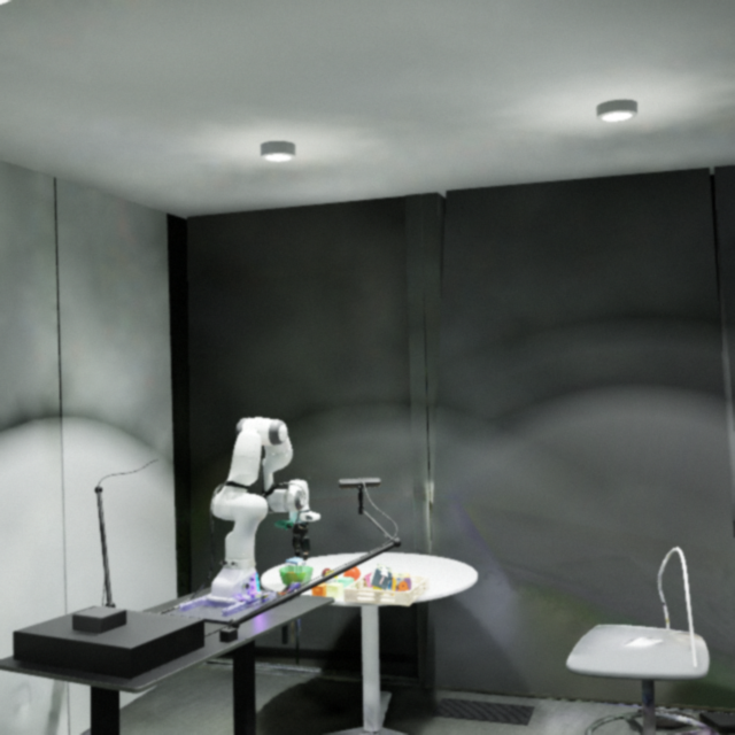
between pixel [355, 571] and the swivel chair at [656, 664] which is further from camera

Probably pixel [355, 571].

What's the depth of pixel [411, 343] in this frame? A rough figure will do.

Approximately 4.7m.

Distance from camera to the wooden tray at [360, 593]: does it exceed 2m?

yes

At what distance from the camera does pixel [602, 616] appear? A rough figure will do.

It's about 4.4m away.

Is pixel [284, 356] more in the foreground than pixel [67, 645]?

no

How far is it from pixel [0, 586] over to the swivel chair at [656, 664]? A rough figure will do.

Around 2.6m, point to point.

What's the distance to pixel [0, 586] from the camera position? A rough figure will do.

The camera is 3.7m from pixel [0, 586].

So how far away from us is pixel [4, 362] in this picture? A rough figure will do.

Roughly 3.7m.

